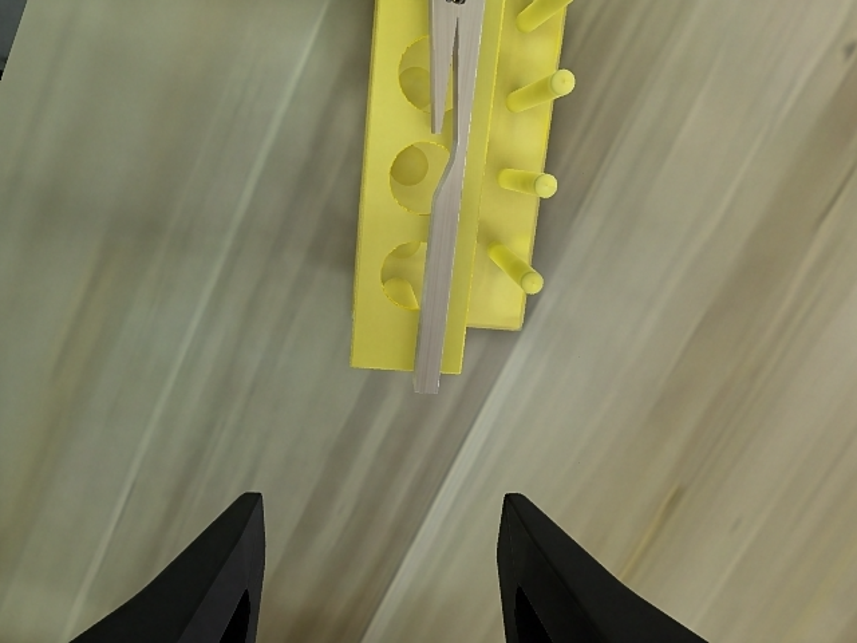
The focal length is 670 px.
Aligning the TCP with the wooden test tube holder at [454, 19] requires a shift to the right.
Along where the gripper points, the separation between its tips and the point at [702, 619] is 17 cm.
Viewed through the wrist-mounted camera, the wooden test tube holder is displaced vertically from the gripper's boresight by 7 cm up.
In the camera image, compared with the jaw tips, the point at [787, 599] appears lower.
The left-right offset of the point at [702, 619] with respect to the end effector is 17 cm right.
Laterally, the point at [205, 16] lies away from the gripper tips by 7 cm left.
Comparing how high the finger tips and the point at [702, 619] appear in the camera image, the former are higher.
